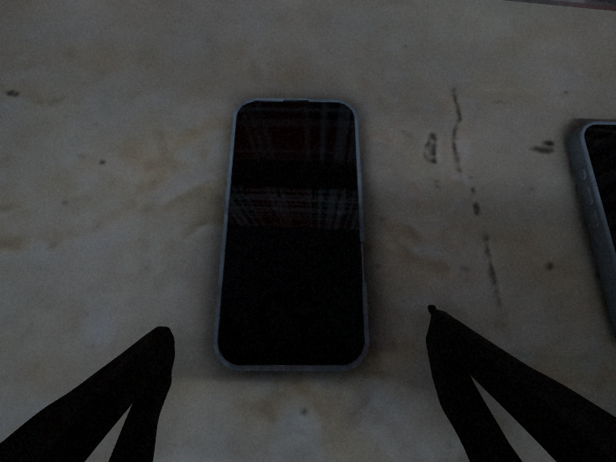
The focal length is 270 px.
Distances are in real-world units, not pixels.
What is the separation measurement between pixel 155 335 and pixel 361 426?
0.11m

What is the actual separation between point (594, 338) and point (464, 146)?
12.9cm

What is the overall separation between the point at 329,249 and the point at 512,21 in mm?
233

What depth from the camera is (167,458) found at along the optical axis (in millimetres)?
123

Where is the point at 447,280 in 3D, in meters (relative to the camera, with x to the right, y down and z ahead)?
(0.078, 0.028, 0.151)

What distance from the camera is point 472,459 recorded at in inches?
3.18

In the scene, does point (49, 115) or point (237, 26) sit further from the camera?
point (237, 26)

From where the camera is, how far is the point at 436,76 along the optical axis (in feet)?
0.62

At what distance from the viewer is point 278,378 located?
0.13 m

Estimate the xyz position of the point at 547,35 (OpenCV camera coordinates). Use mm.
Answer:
(181, -147, 203)

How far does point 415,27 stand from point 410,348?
221 mm

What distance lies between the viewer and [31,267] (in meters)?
0.14

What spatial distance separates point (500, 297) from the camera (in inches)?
5.90

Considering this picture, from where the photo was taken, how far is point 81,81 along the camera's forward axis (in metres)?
0.17

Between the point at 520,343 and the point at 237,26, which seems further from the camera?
the point at 237,26

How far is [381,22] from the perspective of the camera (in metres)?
0.20

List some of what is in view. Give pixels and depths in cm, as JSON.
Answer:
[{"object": "blue phone case", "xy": [604, 243], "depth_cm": 15.2}]

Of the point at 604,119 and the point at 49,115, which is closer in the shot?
the point at 49,115
